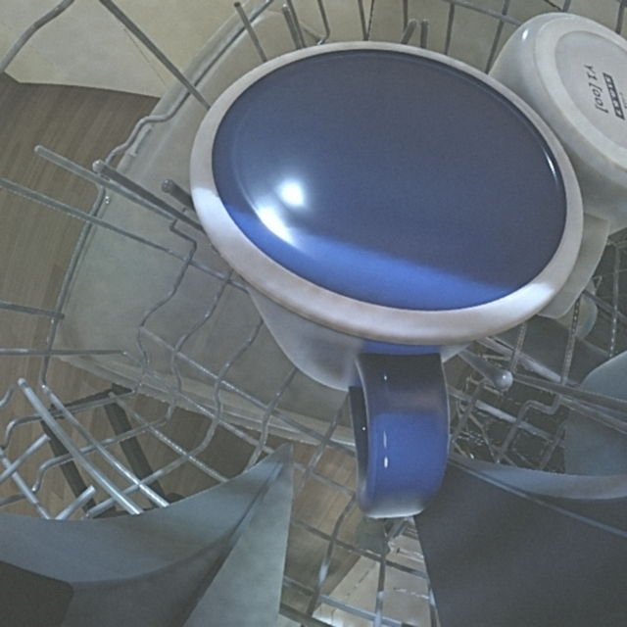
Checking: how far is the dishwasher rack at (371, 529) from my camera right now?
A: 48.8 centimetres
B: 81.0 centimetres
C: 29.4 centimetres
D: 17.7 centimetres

D: 17.7 centimetres

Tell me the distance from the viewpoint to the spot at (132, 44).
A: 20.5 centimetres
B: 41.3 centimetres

B: 41.3 centimetres

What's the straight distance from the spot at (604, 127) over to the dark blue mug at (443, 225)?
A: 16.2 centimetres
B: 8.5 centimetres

B: 8.5 centimetres

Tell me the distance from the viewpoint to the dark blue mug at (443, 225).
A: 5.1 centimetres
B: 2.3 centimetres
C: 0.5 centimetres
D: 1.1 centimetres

A: 5.1 centimetres

